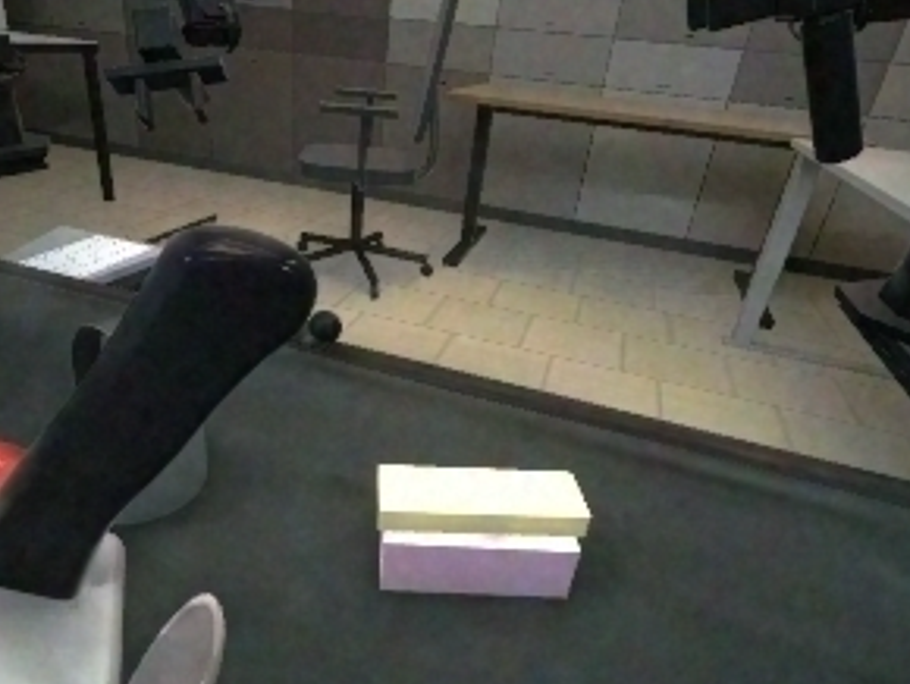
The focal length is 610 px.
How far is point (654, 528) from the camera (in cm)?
26.0
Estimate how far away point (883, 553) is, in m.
0.258
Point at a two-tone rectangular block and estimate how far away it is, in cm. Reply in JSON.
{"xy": [522, 516], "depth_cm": 21.0}
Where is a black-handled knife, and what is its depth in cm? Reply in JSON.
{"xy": [152, 384], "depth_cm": 7.1}
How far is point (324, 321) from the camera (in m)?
0.370
